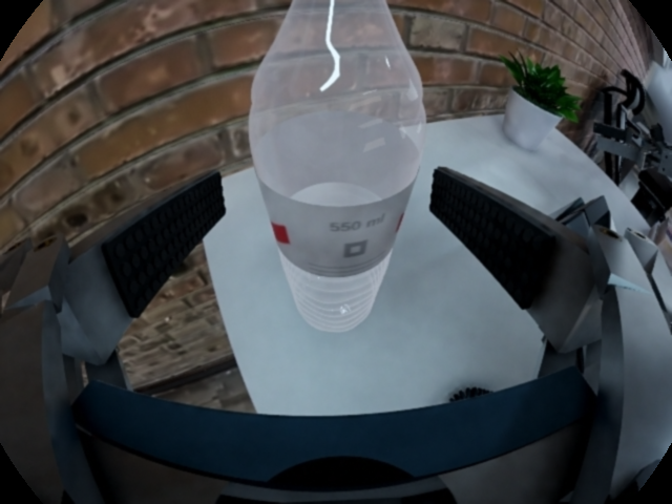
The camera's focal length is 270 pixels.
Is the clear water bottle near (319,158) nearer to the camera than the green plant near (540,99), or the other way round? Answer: the clear water bottle
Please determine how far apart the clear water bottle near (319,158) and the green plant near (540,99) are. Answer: approx. 49 cm
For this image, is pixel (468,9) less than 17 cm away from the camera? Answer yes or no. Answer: no
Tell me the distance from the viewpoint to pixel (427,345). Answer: approx. 20 cm
